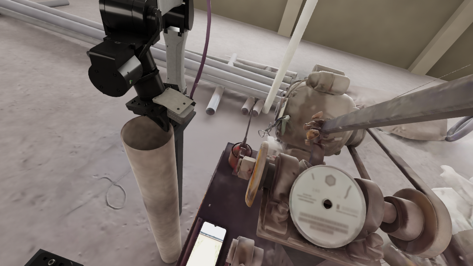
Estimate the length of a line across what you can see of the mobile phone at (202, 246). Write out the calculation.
Actual size ≈ 9.0 cm
Edges: (188, 241), (220, 253)
Size in the image = √((220 - 188)² + (253 - 241)²) = 34 px
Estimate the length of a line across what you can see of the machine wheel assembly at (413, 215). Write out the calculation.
Actual size ≈ 8.1 cm
Edges: (391, 236), (430, 201)
Size in the image = √((430 - 391)² + (236 - 201)²) = 52 px
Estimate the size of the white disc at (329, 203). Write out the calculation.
Actual size ≈ 12.0 cm
Edges: (300, 233), (354, 179)
Size in the image = √((354 - 300)² + (233 - 179)²) = 76 px
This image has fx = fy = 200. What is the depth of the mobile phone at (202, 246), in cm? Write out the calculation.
Distance from the camera = focal length × actual size / size in the image = 200 × 9.0 / 34 = 52.9 cm
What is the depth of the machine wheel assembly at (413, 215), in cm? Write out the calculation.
Distance from the camera = focal length × actual size / size in the image = 200 × 8.1 / 52 = 31.2 cm
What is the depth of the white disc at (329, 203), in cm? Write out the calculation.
Distance from the camera = focal length × actual size / size in the image = 200 × 12.0 / 76 = 31.6 cm
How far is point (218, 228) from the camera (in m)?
0.552
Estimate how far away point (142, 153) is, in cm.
40.6
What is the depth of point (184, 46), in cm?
59.3
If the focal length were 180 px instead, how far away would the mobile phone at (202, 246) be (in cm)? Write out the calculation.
Distance from the camera = focal length × actual size / size in the image = 180 × 9.0 / 34 = 47.6 cm
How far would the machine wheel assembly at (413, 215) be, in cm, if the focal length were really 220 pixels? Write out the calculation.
Distance from the camera = focal length × actual size / size in the image = 220 × 8.1 / 52 = 34.3 cm
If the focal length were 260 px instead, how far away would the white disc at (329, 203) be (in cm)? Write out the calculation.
Distance from the camera = focal length × actual size / size in the image = 260 × 12.0 / 76 = 41.1 cm
